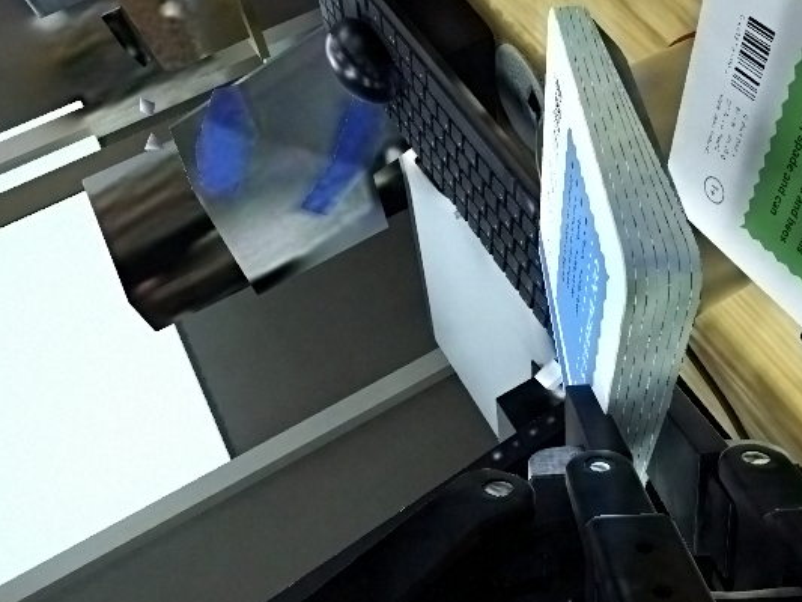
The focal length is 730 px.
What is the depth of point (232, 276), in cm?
161.2
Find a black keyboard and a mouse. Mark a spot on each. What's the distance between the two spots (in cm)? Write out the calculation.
Black keyboard: pixel (426, 97), depth: about 54.0 cm
Mouse: pixel (346, 47), depth: about 57.3 cm
Difference across the image: about 8.1 cm
Depth difference = 57.3 - 54.0 = 3.3 cm
Distance = sqrt(difference across the image^2 + depth difference^2) = sqrt(8.1^2 + 3.3^2) = 8.7 cm
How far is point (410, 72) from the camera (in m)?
0.548
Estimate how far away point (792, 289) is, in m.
0.222
